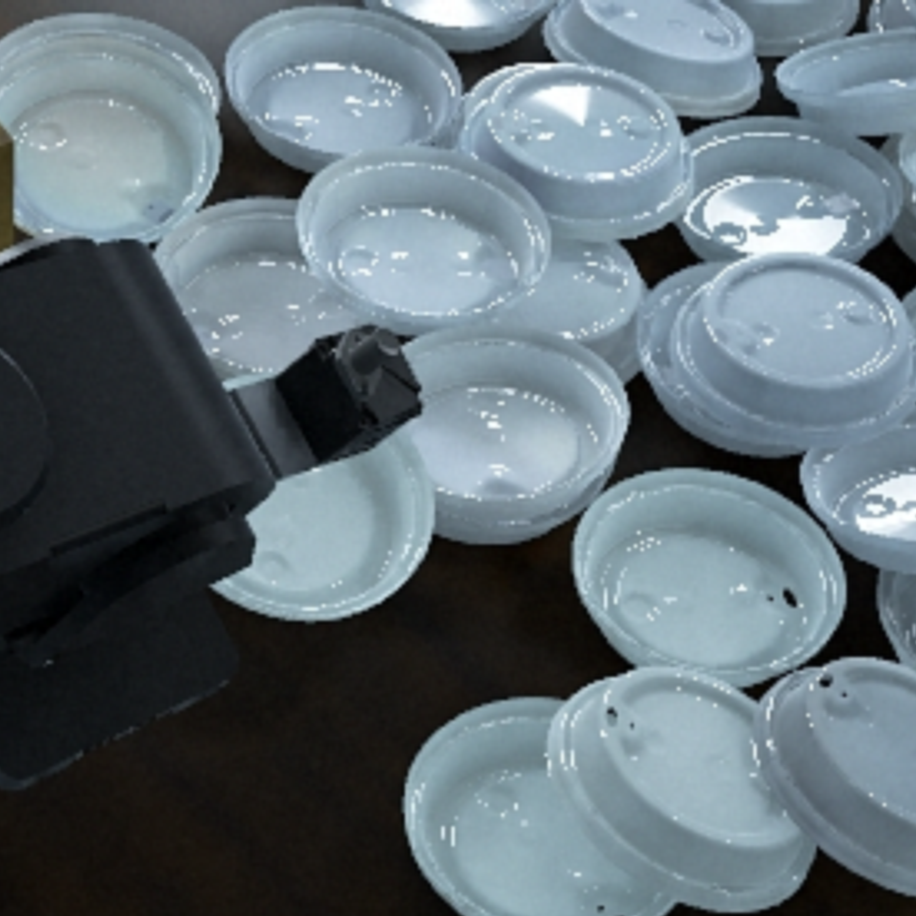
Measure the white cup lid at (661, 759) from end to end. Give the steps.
Physical size ≈ 8.0 cm
Endpoints: (625, 673), (725, 912)
Apparent size = √((725 - 625)² + (912 - 673)²) = 259 px
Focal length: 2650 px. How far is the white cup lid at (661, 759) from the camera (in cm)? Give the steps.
Depth = focal length · physical size / apparent size = 2650 · 8.0 / 259 = 81.9 cm
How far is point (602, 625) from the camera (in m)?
0.85
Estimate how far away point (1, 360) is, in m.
0.50
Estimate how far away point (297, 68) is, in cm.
104.7
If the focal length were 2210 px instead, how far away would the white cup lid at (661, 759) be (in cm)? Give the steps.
Depth = focal length · physical size / apparent size = 2210 · 8.0 / 259 = 68.3 cm
